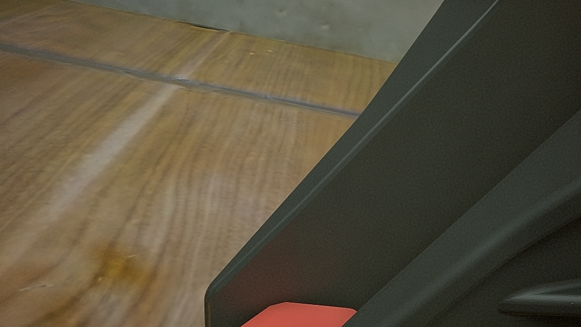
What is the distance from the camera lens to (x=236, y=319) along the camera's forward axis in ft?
0.346

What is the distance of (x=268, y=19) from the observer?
74.4 centimetres

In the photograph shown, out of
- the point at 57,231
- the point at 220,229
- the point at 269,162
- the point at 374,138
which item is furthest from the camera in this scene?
the point at 269,162

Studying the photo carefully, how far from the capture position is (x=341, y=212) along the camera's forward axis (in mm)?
105

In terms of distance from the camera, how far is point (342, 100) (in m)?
0.569

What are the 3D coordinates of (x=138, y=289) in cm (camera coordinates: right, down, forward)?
(-6.0, 5.0, 27.0)

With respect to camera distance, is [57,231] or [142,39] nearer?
[57,231]

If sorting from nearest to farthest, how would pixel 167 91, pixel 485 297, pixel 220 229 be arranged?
pixel 485 297, pixel 220 229, pixel 167 91

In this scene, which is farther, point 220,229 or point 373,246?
point 220,229

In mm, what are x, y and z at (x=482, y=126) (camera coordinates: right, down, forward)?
(31, -6, 110)

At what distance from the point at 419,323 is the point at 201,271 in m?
0.220

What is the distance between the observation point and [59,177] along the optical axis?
0.348 metres

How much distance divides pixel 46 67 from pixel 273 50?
0.812ft

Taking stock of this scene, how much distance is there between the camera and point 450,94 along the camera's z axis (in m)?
0.105

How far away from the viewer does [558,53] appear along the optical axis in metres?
0.111

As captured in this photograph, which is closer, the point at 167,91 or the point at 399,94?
the point at 399,94

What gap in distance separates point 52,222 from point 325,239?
22.9cm

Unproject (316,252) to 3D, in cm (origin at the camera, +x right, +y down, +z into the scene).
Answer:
(0.4, 1.4, 10.6)

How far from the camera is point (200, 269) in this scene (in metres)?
0.291

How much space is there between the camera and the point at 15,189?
1.077ft

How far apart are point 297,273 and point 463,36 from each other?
44 mm

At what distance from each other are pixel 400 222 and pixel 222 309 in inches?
1.24

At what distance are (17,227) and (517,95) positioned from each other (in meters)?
0.245
